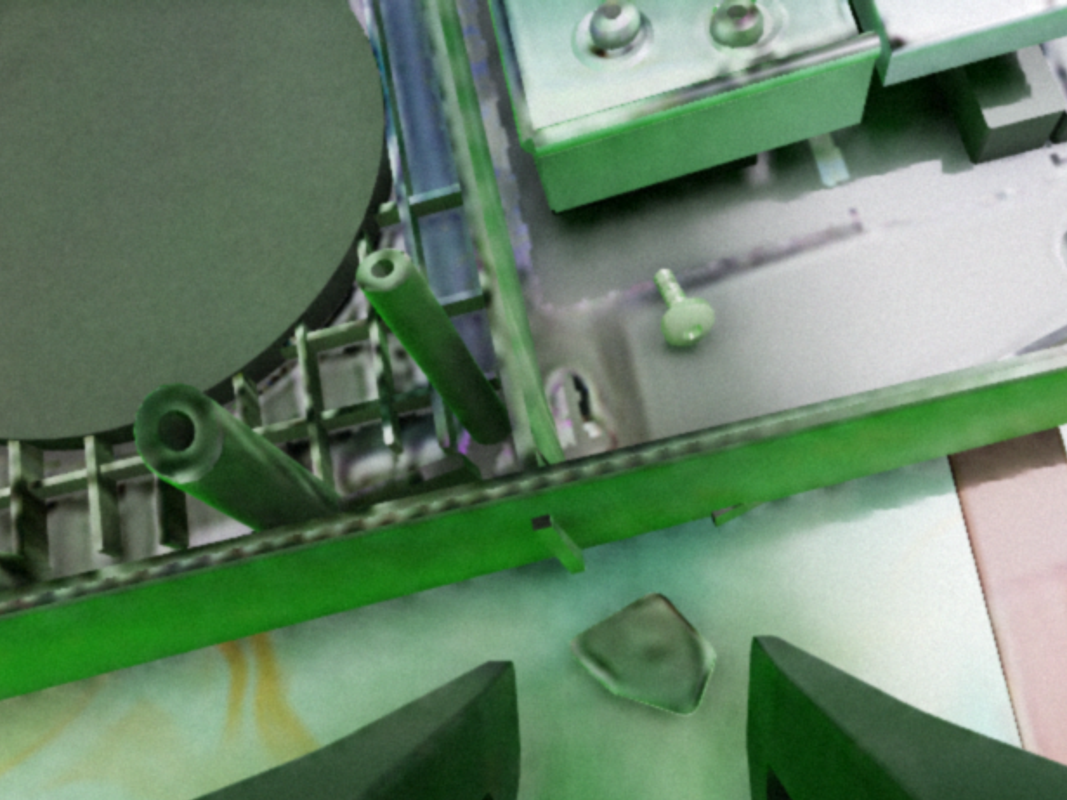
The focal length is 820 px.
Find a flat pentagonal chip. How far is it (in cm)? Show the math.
Pixel: (651, 658)
Endpoints: (609, 616), (698, 705)
Size in the image = sqrt((698 - 609)^2 + (705 - 616)^2) = 126 px
Physical size: about 1.7 cm
Distance from the camera = focal length * physical size / size in the image = 820 * 1.7 / 126 = 11.1 cm
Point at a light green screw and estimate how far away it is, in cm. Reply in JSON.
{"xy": [680, 330], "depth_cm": 11.3}
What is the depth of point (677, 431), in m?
0.115
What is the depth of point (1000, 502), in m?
0.113
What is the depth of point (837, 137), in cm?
12.6
